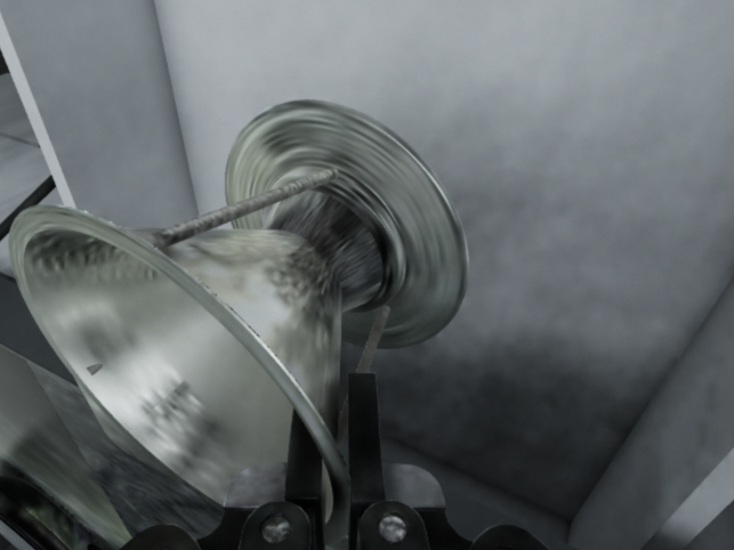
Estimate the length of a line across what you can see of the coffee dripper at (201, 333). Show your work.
True size ≈ 13.0 cm
Edge pixels: (139, 460), (317, 100)
Apparent size = √((317 - 139)² + (460 - 100)²) = 402 px
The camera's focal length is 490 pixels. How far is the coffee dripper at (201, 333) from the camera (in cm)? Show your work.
Depth = focal length · true size / apparent size = 490 · 13.0 / 402 = 15.8 cm
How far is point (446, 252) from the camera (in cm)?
15.2
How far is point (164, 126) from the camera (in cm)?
34.1
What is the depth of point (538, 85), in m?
0.227
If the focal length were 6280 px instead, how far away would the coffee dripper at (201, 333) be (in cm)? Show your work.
Depth = focal length · true size / apparent size = 6280 · 13.0 / 402 = 203.1 cm
